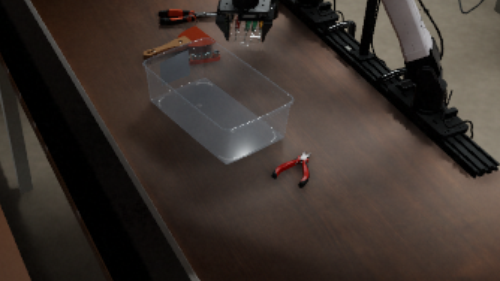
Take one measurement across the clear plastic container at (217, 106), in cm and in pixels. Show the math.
Physical size: about 20.1 cm
Edges: (187, 131), (244, 62)
Apparent size = sqrt((244 - 187)^2 + (131 - 62)^2) = 89 px
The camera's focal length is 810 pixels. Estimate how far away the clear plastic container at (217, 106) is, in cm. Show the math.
Depth = focal length * physical size / apparent size = 810 * 20.1 / 89 = 182.9 cm
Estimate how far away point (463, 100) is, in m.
3.06
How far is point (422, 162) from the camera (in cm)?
164.7
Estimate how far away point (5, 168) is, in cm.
281.9
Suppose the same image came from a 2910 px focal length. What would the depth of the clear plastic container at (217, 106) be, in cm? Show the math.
Depth = focal length * physical size / apparent size = 2910 * 20.1 / 89 = 657.2 cm
